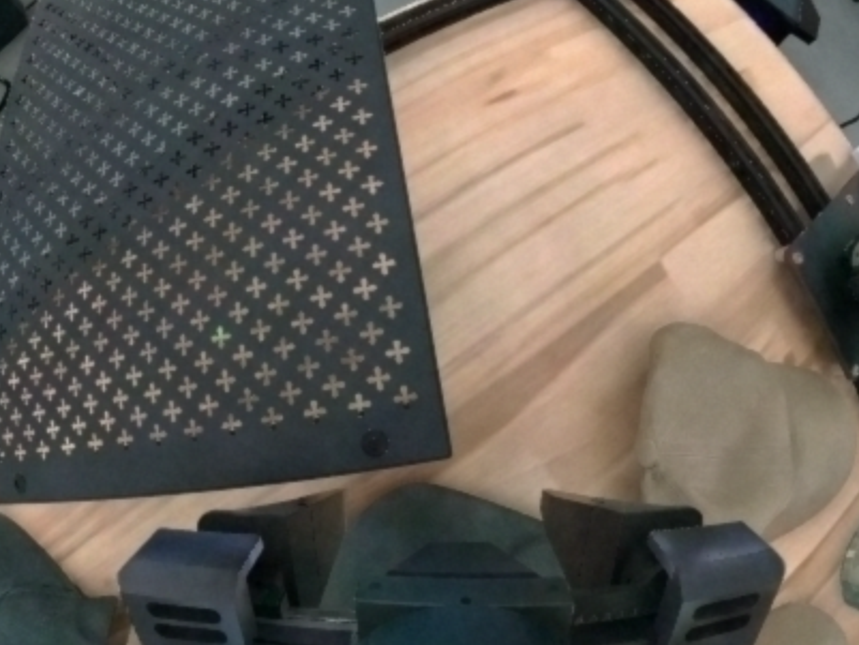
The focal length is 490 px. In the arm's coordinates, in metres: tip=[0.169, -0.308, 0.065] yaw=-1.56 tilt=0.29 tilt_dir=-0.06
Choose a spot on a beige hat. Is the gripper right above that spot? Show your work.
Beige hat: at (692, 436)
Spot straight below the gripper: (438, 468)
Error right in the image ≈ 0.142 m
Error up in the image ≈ 0.019 m
Image right, in the arm's axes = (cos(yaw), sin(yaw)) = (cos(-1.56), sin(-1.56)) = (0.011, -1.000)
Image up, in the arm's axes = (-sin(yaw), cos(yaw)) = (1.000, 0.011)
Move = error right × image right + error up × image up = 0.142 × (0.011, -1.000) + 0.019 × (1.000, 0.011) = (0.021, -0.142) m
Target = tip + move = (0.169, -0.308) + (0.021, -0.142) = (0.190, -0.450) m
Length of the move = √(0.021² + (-0.142)²) = 0.144 m
Lined up (within 0.02 m)? 0.144 ≥ 0.02, so no
